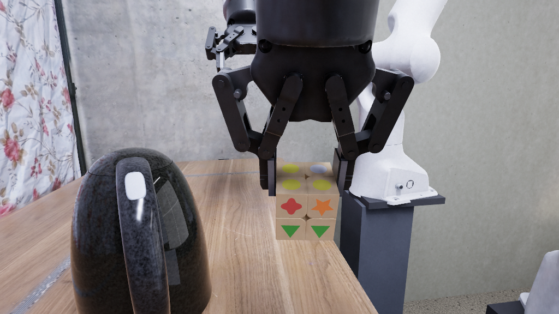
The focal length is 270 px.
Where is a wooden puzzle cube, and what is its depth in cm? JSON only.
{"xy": [295, 197], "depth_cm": 21.1}
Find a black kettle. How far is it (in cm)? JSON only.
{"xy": [129, 188], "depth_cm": 25.3}
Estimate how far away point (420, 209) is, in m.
1.383
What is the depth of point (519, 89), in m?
1.303
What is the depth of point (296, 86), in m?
0.176
